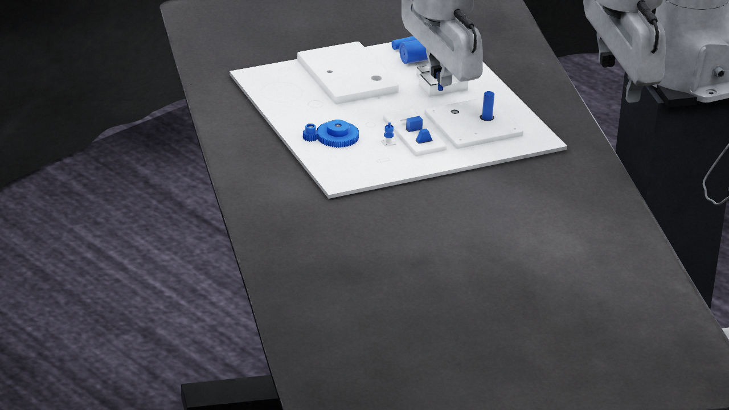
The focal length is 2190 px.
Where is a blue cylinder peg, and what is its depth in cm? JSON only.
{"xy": [486, 113], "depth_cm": 326.2}
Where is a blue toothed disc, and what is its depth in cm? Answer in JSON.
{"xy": [339, 136], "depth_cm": 320.7}
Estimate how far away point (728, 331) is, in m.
3.762
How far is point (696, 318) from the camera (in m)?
2.881
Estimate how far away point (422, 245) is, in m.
3.004
